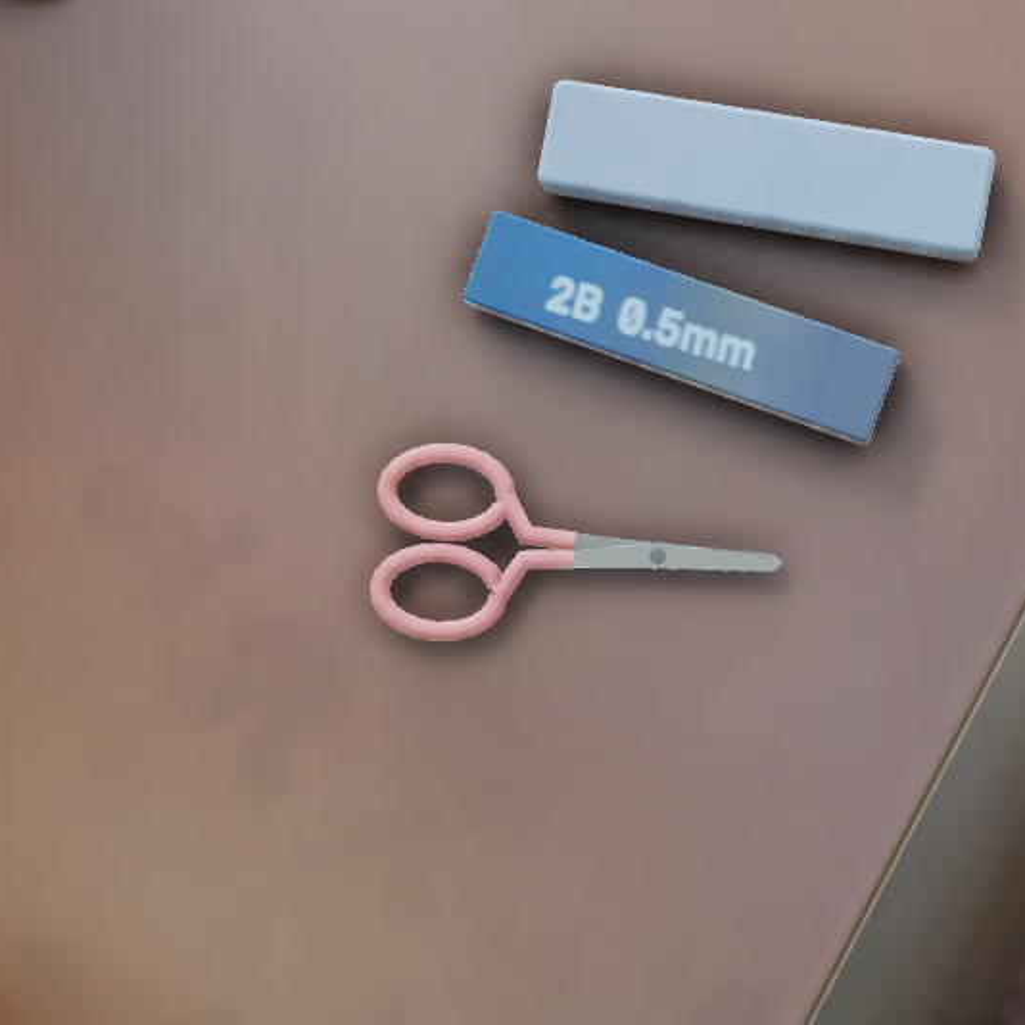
Give me the longest visible dimension of the blue flat box.
=> 10.2cm.
how long is the grey-blue oblong case
=> 10.6cm.
Determine whether the grey-blue oblong case is narrower than 1.4cm. True or false?
=> False.
